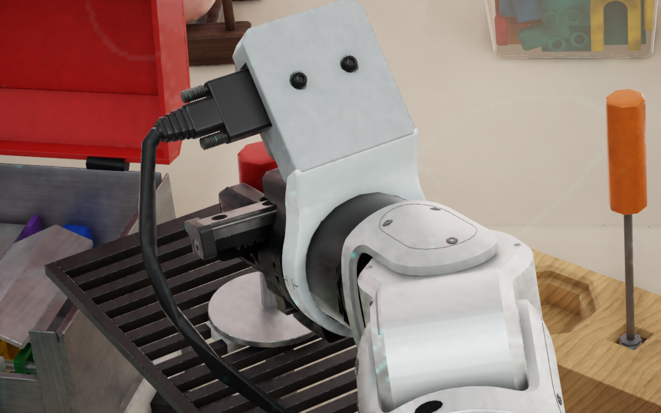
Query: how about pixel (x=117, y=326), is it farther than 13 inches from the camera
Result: yes
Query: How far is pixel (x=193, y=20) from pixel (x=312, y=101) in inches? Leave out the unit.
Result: 24.2
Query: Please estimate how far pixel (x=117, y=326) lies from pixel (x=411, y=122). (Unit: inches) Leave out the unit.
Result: 7.2
